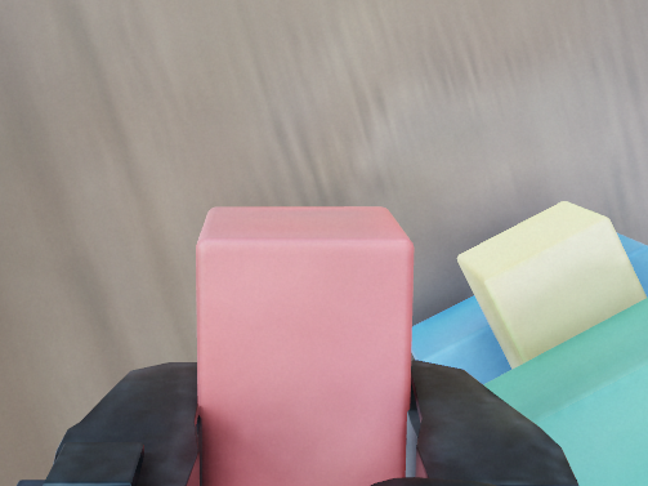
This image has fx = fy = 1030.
Work out which of the point at <571, 442> and the point at <43, 74> is closer to the camera.
Answer: The point at <571, 442>
does the point at <446, 298> sit closer to the lens than the yellow block at pixel <549, 267> does
Return a boolean.
Answer: False
10 cm — is the point at <41, 67> closer than that to the camera? Return a boolean.
Answer: False
Next: the point at <580, 261> or the point at <344, 316>, which is closer to the camera?
Answer: The point at <344, 316>
the depth at the point at <402, 13>?
Answer: About 26.5 cm
Determine the distance from the point at <43, 74> to the point at <571, 442>.
Answer: About 15.7 cm
Calculate the distance from the point at <580, 261> to the yellow block at pixel <549, 267>.
Answer: About 0.7 cm
